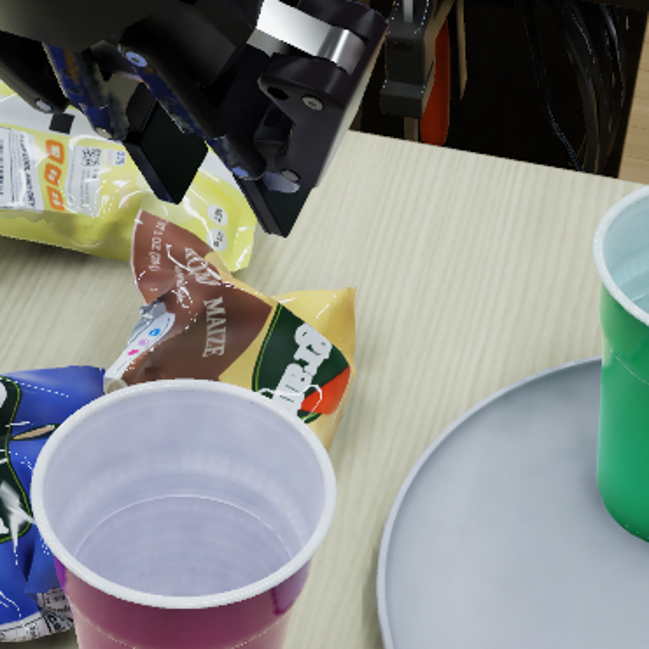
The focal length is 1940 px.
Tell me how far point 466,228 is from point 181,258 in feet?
0.543

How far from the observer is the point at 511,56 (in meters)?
1.555

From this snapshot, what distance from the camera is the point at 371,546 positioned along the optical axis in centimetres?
72.8

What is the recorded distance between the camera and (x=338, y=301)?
31.13 inches

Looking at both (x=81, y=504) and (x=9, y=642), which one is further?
(x=9, y=642)

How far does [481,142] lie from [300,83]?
116.8 cm

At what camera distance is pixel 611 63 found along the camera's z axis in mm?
1041

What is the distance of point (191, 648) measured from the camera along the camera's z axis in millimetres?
573

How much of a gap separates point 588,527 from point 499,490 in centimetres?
3.7

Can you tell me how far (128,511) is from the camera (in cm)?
63.8

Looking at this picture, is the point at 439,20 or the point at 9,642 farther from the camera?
the point at 439,20

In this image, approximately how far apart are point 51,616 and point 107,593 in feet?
0.415

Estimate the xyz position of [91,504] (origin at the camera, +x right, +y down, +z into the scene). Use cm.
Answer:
(-7.5, 5.8, 62.3)

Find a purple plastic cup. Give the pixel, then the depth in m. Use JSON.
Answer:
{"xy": [195, 513], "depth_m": 0.645}

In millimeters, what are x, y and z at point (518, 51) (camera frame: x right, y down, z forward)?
(155, -218, 1551)

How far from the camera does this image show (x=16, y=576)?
676 mm

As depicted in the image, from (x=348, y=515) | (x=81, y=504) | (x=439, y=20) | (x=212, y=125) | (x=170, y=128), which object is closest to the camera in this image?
(x=212, y=125)

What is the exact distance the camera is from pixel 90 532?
627 mm
